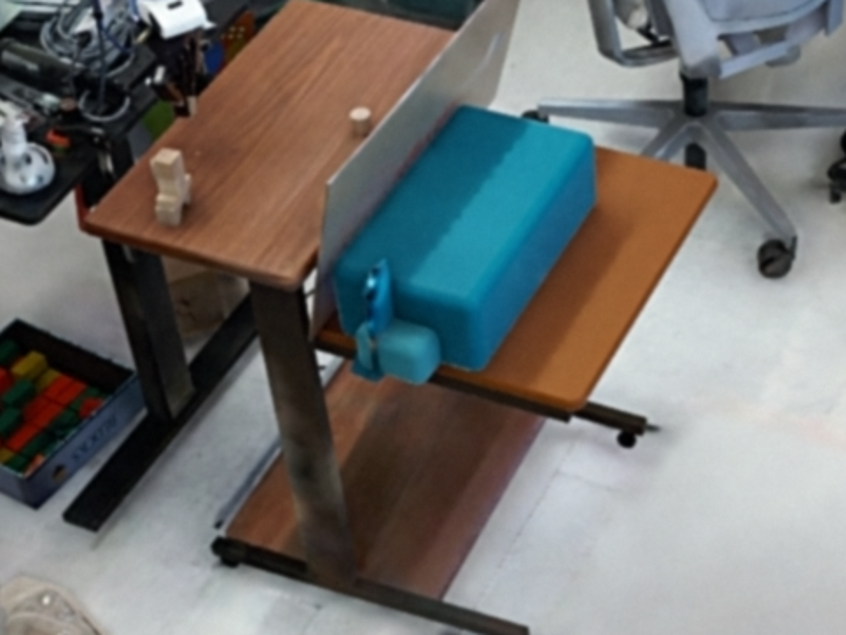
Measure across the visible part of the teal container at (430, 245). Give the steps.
Real span: about 24.5 cm
Edges: (386, 197), (532, 296)
Span in the image = sqrt((532 - 386)^2 + (296 - 197)^2) = 176 px
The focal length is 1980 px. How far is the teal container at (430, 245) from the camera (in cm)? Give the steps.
Distance from the camera = focal length * real span / span in the image = 1980 * 24.5 / 176 = 275.6 cm
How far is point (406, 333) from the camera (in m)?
2.65
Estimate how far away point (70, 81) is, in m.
2.65
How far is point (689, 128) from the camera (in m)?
3.80
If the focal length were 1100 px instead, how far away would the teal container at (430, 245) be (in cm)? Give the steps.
Distance from the camera = focal length * real span / span in the image = 1100 * 24.5 / 176 = 153.1 cm
